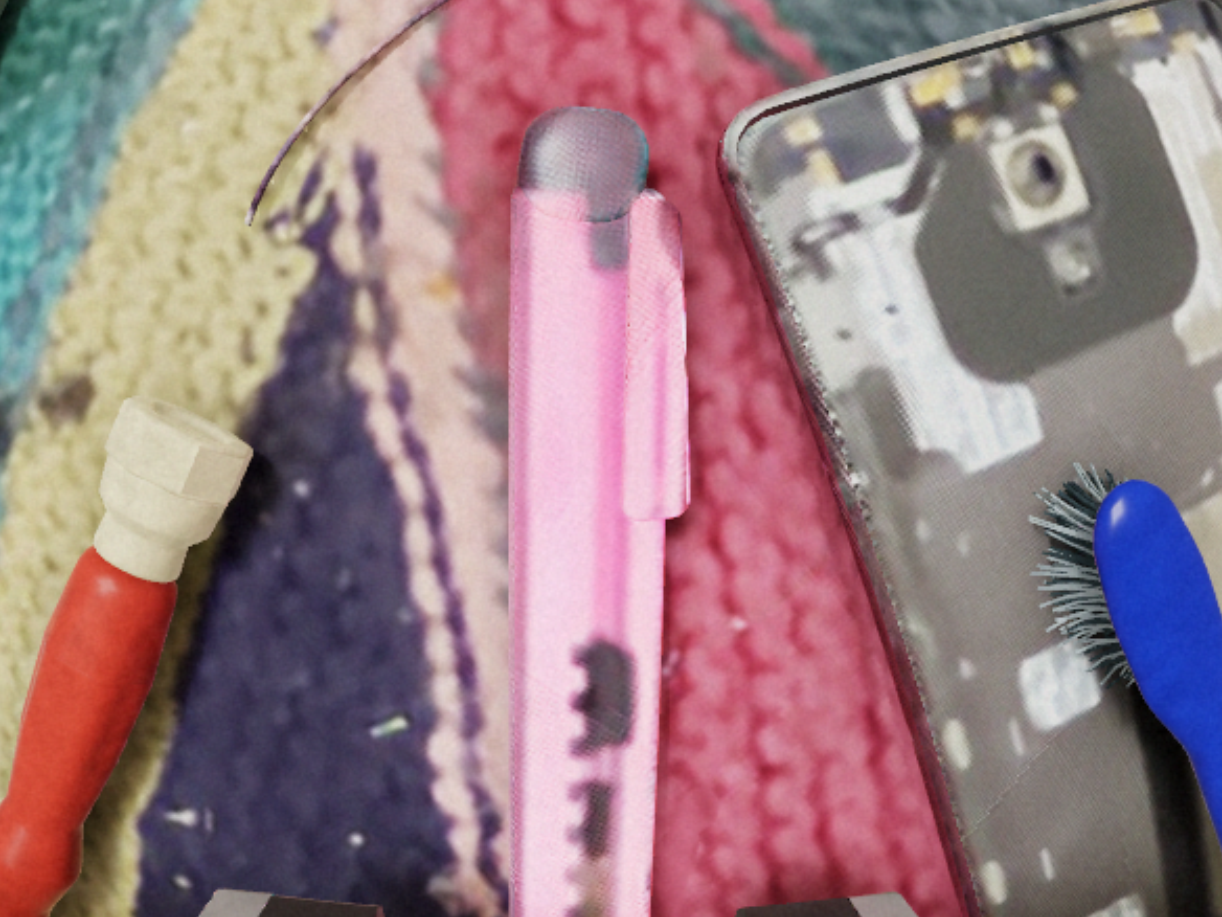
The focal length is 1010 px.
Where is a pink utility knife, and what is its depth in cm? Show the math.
Location: (563, 580)
Opposite edges: (508, 702), (659, 702)
Span in the image = 659 - 508 = 151 px
Real span ≈ 1.6 cm
Depth = focal length × real span / span in the image = 1010 × 1.6 / 151 = 10.7 cm
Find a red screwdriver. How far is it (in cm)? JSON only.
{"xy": [191, 484], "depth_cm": 9.9}
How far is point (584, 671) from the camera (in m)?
0.104
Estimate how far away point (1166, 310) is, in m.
0.109
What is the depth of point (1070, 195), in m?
0.109
